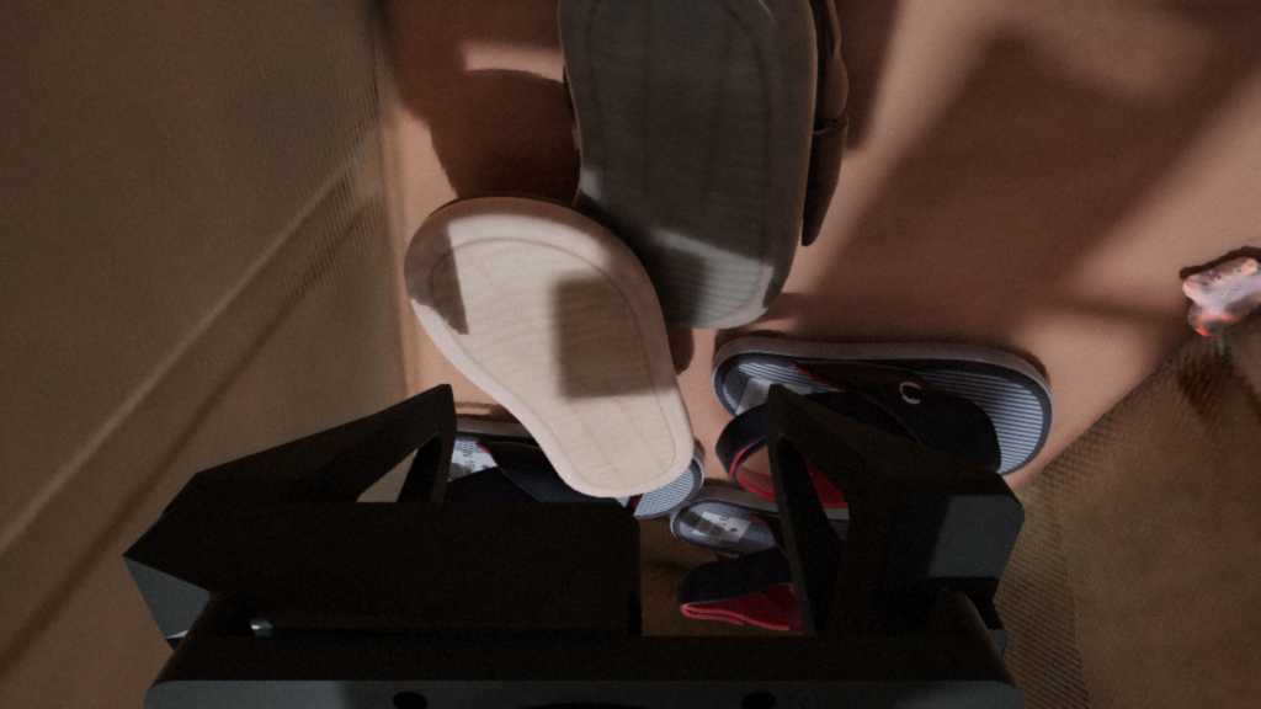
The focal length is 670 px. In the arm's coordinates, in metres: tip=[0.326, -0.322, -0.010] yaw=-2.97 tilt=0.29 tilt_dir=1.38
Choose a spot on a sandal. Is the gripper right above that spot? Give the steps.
Sandal: at (485, 262)
Going straight down, the gripper lands at: (622, 331)
Offset right in the picture ~ -0.035 m
Offset up in the picture ~ 0.026 m
Picture right, in the arm's axes = (cos(yaw), sin(yaw)) = (cos(-2.97), sin(-2.97)) = (-0.985, -0.171)
Picture up, in the arm's axes = (-sin(yaw), cos(yaw)) = (0.171, -0.985)
Move = offset right * picture right + offset up * picture up = -0.035 * (-0.985, -0.171) + 0.026 * (0.171, -0.985) = (0.039, -0.020) m
Target = tip + move = (0.326, -0.322) + (0.039, -0.020) = (0.365, -0.342) m
Distance to move = sqrt(0.039**2 + (-0.020)**2) = 0.044 m
Lined up (within 0.02 m)? 0.044 >= 0.02, so no
